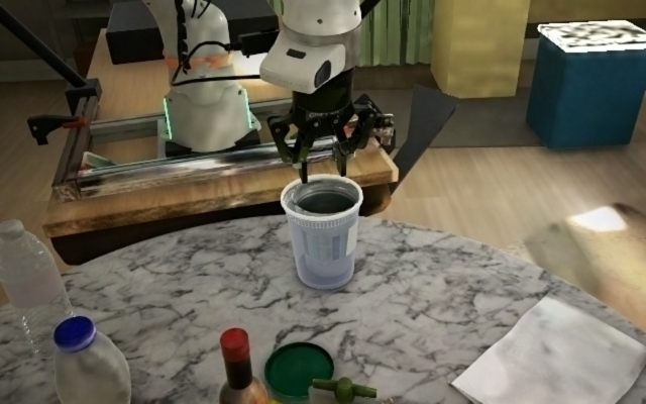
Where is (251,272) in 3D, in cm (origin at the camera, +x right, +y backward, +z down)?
(-11.1, -86.9, 10.9)

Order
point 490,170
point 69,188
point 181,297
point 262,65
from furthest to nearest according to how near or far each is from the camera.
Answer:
1. point 490,170
2. point 69,188
3. point 181,297
4. point 262,65

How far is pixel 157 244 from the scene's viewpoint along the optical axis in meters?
0.938

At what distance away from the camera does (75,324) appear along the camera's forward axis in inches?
23.53

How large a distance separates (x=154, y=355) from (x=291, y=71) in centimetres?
41.5

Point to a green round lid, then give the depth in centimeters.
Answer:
(301,362), 71.0 centimeters

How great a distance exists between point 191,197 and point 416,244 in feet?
1.280

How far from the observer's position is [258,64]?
60.14 inches

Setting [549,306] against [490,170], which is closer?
[549,306]

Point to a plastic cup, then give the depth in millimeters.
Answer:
(313, 239), 771 millimeters

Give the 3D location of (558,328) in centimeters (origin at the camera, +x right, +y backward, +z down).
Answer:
(31.3, -74.2, 16.8)

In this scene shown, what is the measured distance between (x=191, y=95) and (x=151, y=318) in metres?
0.382

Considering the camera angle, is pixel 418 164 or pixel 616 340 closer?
pixel 616 340

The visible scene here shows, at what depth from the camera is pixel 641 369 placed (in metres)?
0.683

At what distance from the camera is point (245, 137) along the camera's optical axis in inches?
40.45

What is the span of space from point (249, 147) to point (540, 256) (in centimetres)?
140.1

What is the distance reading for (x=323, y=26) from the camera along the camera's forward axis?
0.587m

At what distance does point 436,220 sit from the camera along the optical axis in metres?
2.246

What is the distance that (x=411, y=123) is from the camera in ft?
5.297
